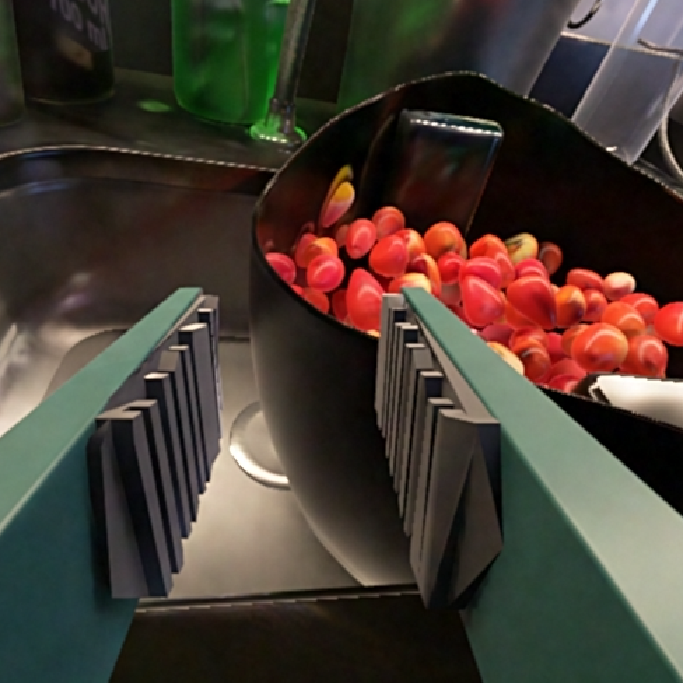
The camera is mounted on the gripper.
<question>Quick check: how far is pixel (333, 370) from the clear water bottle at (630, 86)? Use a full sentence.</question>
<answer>Measured in 3D, the distance from pixel (333, 370) to the clear water bottle at (630, 86) is 520 mm.</answer>
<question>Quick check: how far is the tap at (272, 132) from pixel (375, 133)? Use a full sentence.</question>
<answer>Measured in 3D, the distance from the tap at (272, 132) to pixel (375, 133) is 123 mm.</answer>
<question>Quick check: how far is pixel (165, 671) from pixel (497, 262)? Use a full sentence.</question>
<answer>Measured in 3D, the distance from pixel (165, 671) to pixel (497, 262) is 258 mm.</answer>
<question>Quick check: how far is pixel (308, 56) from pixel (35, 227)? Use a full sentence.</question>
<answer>Measured in 3D, the distance from pixel (308, 56) to pixel (35, 227) is 334 mm.</answer>
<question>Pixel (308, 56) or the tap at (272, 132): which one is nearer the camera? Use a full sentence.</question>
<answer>Pixel (308, 56) and the tap at (272, 132) differ in depth, and the closer of them is the tap at (272, 132).</answer>
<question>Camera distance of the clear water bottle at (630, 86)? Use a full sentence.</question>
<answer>The z-distance from the camera to the clear water bottle at (630, 86) is 486 mm.</answer>
